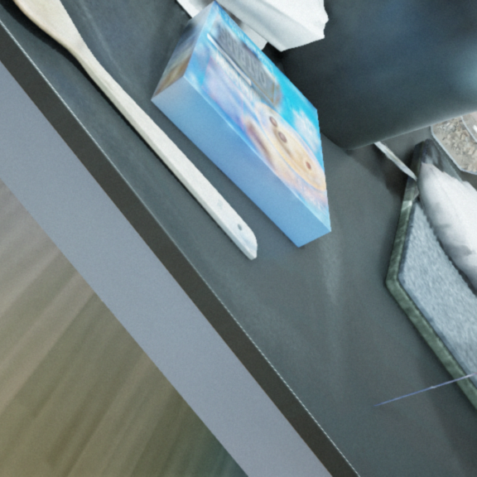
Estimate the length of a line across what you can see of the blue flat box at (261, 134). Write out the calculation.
True span ≈ 19.6 cm
Edge pixels: (177, 44), (327, 205)
Apparent span = √((327 − 177)² + (205 − 44)²) = 220 px
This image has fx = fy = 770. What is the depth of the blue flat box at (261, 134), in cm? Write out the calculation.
Depth = focal length × true span ÷ apparent span = 770 × 19.6 ÷ 220 = 68.6 cm
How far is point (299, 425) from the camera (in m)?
0.61
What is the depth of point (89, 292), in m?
1.60
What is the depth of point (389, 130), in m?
0.83
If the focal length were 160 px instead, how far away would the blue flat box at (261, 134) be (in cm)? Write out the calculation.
Depth = focal length × true span ÷ apparent span = 160 × 19.6 ÷ 220 = 14.3 cm
